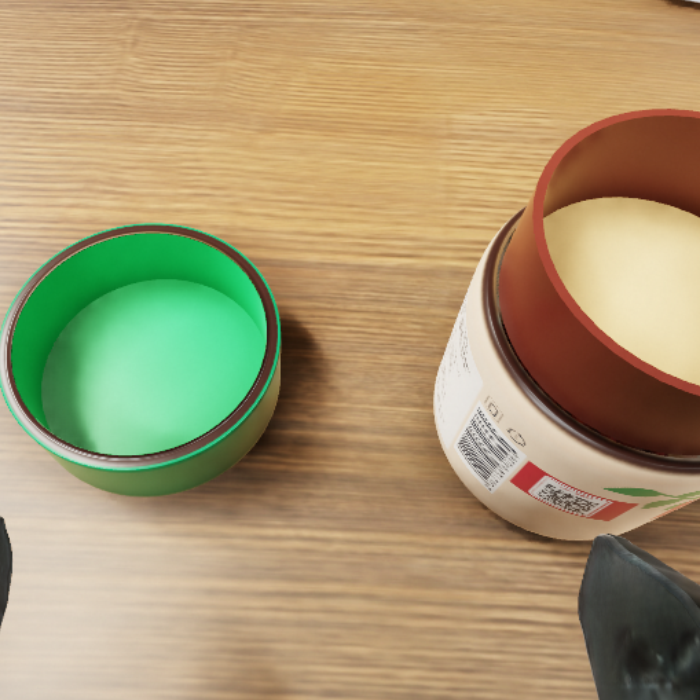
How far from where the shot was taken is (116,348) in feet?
0.611

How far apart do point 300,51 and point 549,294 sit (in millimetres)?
176

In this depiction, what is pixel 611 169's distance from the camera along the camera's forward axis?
0.140 m

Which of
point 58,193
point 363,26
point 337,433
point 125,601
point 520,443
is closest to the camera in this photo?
point 520,443

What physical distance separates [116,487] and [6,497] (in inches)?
1.18

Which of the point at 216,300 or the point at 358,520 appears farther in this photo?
the point at 216,300

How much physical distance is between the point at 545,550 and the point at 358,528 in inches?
1.81

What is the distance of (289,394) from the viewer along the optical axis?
18.7cm

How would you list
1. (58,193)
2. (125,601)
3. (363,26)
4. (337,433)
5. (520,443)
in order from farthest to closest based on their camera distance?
(363,26), (58,193), (337,433), (125,601), (520,443)

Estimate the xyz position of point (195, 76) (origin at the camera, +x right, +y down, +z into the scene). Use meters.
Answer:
(-0.054, -0.095, 0.239)

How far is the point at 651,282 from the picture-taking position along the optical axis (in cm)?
13.8

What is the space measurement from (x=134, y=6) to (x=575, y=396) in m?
0.225

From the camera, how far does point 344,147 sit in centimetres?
22.8

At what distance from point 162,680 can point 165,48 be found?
0.668ft

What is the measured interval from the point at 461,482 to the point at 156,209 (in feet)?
0.399

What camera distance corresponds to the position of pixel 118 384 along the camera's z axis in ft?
0.596

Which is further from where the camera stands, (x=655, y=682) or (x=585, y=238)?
(x=585, y=238)

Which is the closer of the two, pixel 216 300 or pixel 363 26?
pixel 216 300

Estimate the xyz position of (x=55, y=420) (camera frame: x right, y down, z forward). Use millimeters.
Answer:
(-76, 18, 176)

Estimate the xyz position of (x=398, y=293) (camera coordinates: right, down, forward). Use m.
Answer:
(0.014, -0.017, 0.204)

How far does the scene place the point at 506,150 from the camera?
232 mm

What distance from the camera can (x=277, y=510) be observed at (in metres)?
0.172

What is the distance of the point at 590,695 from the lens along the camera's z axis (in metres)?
0.159
